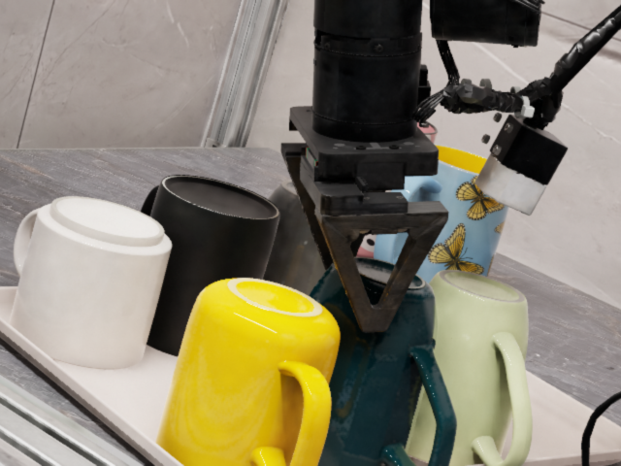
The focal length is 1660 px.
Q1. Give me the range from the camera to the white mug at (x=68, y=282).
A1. 97.7 centimetres from the camera.

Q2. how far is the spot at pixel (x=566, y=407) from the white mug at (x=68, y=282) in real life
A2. About 37.6 centimetres.

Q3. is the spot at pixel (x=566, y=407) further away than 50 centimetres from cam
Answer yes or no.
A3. yes

